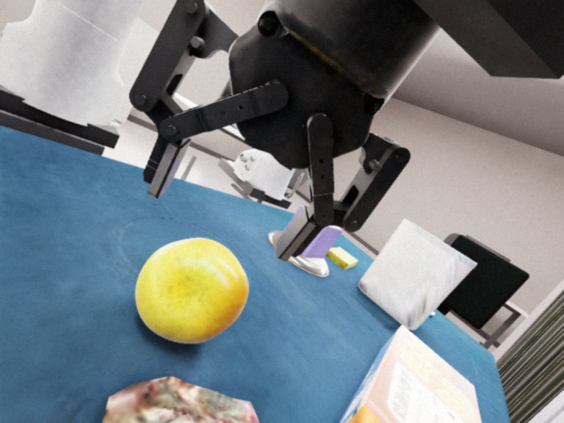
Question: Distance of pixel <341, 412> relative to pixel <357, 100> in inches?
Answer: 9.6in.

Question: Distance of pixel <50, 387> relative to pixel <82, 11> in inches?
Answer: 17.9in.

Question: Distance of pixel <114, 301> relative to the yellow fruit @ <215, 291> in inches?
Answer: 3.5in.

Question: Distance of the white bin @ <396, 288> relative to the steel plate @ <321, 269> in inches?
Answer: 5.9in.

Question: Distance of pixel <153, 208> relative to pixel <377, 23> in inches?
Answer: 13.1in.

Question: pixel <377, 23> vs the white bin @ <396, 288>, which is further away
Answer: The white bin @ <396, 288>.

